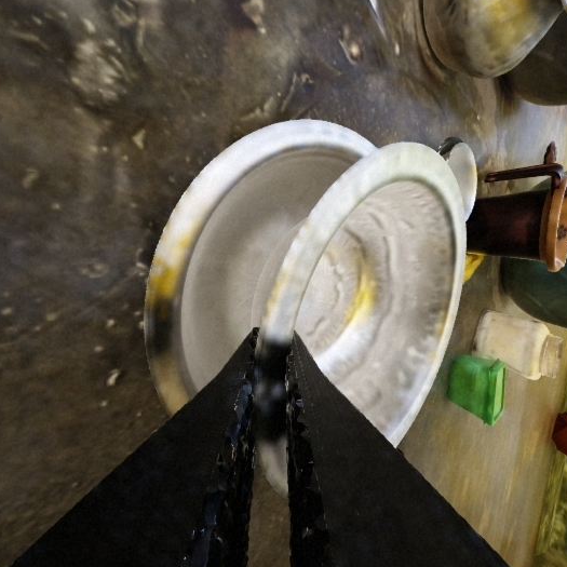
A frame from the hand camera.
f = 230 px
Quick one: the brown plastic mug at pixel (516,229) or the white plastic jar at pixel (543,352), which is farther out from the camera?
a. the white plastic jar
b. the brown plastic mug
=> a. the white plastic jar
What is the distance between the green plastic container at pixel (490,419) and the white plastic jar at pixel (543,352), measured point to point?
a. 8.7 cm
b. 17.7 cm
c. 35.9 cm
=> b. 17.7 cm
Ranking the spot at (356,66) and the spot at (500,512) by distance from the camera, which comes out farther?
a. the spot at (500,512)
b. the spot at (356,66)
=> a. the spot at (500,512)
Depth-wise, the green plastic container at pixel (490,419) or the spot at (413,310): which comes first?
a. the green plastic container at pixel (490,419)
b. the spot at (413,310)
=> b. the spot at (413,310)
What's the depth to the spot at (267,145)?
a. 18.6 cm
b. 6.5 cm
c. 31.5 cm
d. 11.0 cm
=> d. 11.0 cm
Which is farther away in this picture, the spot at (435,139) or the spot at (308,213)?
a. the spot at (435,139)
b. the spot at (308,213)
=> a. the spot at (435,139)
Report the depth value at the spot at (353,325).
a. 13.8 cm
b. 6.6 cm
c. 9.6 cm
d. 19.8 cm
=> d. 19.8 cm
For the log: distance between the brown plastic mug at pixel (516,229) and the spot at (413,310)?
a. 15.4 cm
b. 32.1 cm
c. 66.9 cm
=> b. 32.1 cm
